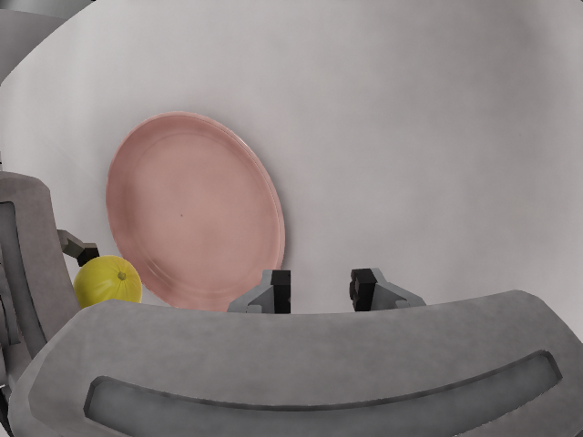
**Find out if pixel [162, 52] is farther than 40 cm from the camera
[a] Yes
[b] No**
[b]

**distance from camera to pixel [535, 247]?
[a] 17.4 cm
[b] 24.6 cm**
[a]

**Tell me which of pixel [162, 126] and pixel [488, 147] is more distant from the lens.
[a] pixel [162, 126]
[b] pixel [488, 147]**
[a]

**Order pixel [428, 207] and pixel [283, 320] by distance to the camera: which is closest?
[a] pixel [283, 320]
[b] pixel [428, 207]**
[a]

